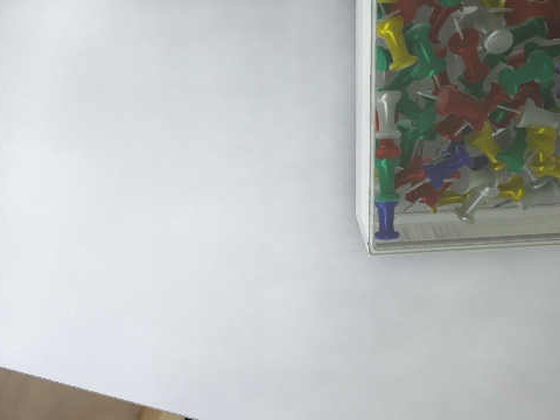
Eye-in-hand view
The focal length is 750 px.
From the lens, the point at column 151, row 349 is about 10 inches away.
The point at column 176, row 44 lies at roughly 8 inches from the camera.
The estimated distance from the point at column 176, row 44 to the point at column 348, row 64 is 2 inches.
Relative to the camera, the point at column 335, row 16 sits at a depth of 8 inches.
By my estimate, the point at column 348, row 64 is 8 inches from the camera.
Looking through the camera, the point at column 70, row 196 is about 9 inches away.
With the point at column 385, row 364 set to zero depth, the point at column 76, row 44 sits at -2 inches.
